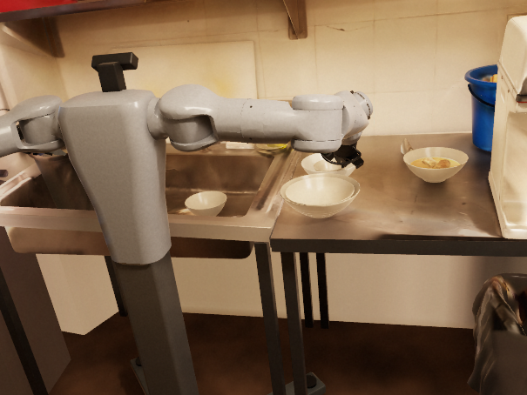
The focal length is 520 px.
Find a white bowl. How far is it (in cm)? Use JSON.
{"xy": [449, 153], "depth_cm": 154.4}
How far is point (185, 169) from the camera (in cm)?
200.5
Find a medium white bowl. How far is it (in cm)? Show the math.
Position in the image: (318, 189)
Endpoints: (285, 190), (354, 190)
Apparent size = 354 − 285 = 69 px
Real size ≈ 18.4 cm
Depth = focal length × real size / apparent size = 520 × 18.4 / 69 = 138.7 cm
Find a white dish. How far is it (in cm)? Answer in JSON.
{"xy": [213, 200], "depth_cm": 186.9}
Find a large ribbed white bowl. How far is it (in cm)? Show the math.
Position in the image: (341, 205)
Endpoints: (280, 195), (356, 195)
Apparent size = 356 − 280 = 76 px
Real size ≈ 20.2 cm
Depth = focal length × real size / apparent size = 520 × 20.2 / 76 = 138.2 cm
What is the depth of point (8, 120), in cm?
120.3
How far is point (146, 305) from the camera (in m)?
1.374
